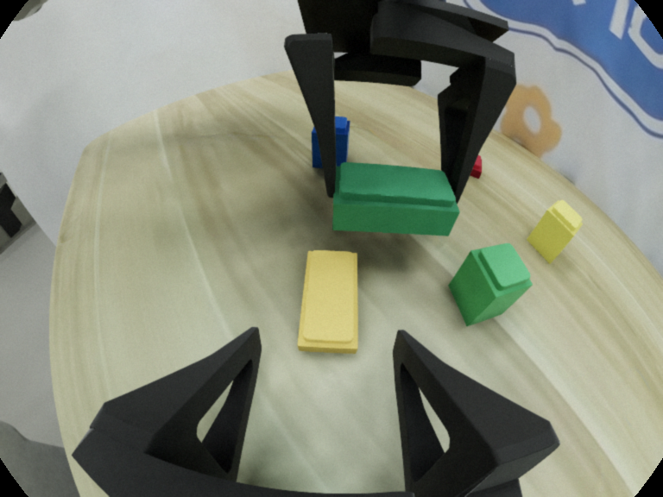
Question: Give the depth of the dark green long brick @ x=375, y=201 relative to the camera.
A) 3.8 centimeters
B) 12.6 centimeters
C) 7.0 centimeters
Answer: B)

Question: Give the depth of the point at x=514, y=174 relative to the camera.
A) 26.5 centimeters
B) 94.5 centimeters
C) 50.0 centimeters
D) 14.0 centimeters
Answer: A)

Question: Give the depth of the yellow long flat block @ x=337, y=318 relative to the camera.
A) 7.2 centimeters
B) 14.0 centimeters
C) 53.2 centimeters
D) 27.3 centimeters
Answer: B)

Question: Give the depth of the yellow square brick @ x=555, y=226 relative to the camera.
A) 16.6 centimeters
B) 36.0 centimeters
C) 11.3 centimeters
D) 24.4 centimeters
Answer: A)

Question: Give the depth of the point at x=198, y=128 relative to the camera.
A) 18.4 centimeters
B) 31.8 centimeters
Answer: B)

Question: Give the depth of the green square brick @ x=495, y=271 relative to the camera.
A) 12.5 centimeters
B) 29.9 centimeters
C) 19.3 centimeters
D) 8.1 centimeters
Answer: A)

